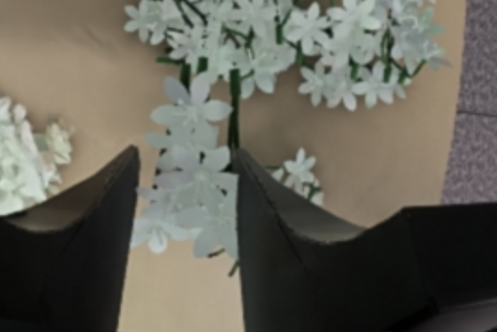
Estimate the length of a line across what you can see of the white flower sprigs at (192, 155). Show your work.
Actual size ≈ 6.6 cm
Edges: (185, 239), (201, 57)
Apparent size = √((201 - 185)² + (239 - 57)²) = 183 px
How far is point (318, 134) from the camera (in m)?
0.276
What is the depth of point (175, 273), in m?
0.293
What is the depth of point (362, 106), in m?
0.273
